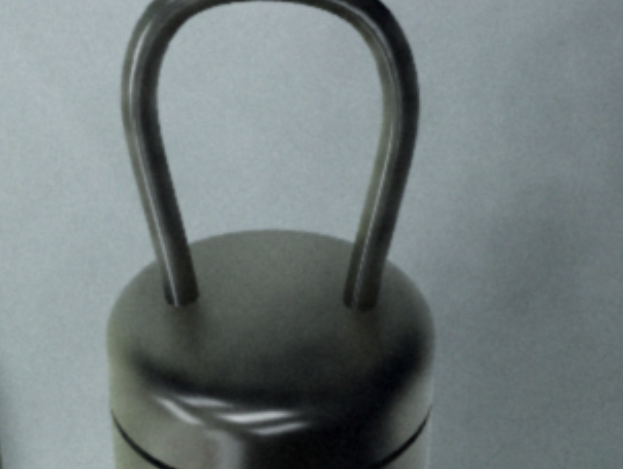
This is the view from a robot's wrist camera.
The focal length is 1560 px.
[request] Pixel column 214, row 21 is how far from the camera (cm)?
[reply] about 25 centimetres
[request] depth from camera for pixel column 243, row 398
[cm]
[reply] about 7 centimetres
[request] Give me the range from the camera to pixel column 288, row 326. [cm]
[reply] about 7 centimetres
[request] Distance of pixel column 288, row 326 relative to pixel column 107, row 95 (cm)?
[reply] about 19 centimetres
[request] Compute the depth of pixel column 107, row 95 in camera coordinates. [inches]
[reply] about 10 inches
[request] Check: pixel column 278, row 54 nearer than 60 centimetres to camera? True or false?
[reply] true
